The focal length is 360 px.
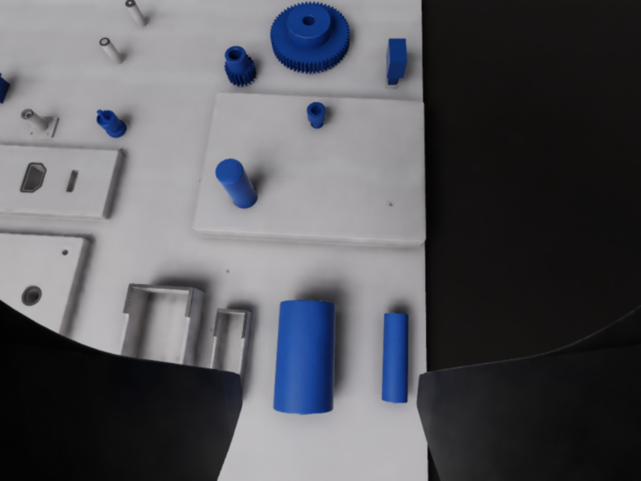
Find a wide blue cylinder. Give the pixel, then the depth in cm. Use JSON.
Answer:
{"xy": [309, 353], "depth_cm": 19.1}

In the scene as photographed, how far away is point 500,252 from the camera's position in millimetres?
241

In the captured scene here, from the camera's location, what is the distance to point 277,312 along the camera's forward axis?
23.0 cm

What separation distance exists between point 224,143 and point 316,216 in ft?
0.275

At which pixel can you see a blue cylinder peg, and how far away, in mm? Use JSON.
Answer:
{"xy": [245, 195], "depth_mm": 222}

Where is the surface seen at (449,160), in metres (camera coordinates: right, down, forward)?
(0.096, -0.059, 0.262)

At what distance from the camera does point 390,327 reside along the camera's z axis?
21.1 centimetres

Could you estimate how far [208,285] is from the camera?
0.777 feet

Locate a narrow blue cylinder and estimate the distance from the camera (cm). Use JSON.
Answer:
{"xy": [391, 325], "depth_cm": 21.1}

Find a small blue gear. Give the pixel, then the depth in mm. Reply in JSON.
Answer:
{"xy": [243, 70], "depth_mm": 269}

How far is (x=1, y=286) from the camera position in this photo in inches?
9.22

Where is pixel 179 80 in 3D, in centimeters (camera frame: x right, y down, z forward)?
(-10.9, -12.5, 28.4)

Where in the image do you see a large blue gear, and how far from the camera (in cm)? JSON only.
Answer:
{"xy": [300, 34], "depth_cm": 26.7}

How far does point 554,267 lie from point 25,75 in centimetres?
42.0

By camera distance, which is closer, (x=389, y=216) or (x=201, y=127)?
(x=389, y=216)

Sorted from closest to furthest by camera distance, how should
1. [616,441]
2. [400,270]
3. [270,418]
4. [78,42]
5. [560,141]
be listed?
[616,441], [270,418], [400,270], [560,141], [78,42]

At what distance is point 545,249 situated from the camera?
24.0 cm

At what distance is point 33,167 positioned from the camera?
0.854 feet

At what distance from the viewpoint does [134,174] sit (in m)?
0.262

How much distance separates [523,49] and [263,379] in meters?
0.320

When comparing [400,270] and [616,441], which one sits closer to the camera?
[616,441]

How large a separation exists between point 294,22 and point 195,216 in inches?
6.47

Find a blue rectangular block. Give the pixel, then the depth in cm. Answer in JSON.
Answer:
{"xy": [394, 55], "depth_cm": 25.2}
